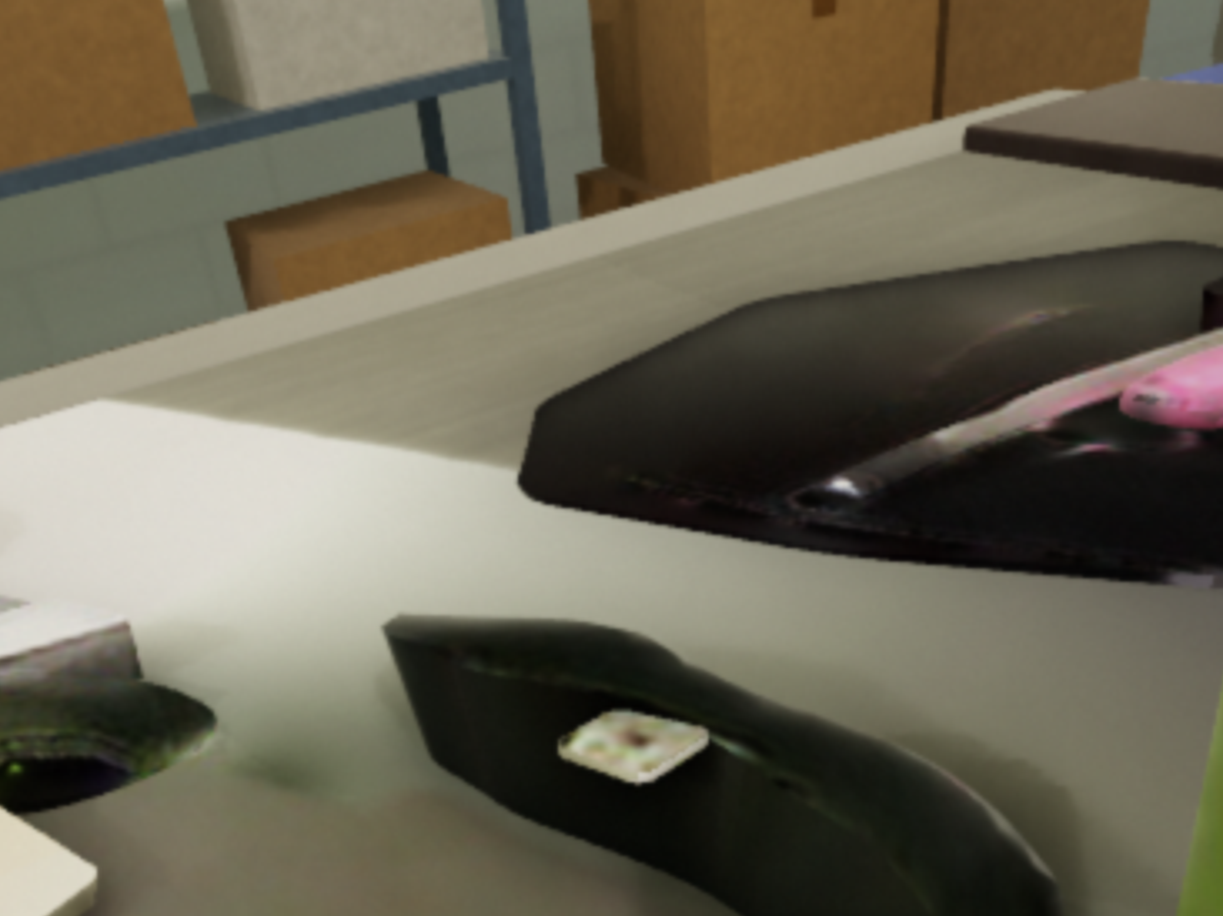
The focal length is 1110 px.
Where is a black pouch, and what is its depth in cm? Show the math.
Pixel: (593, 700)
Edge pixels: (677, 878), (758, 692)
Size in pixels = sqrt((758 - 677)^2 + (878 - 692)^2) = 203 px
True size ≈ 3.2 cm
Depth = focal length * true size / size in pixels = 1110 * 3.2 / 203 = 17.5 cm
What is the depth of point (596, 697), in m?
0.16
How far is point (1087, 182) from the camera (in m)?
0.45
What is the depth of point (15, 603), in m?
0.27
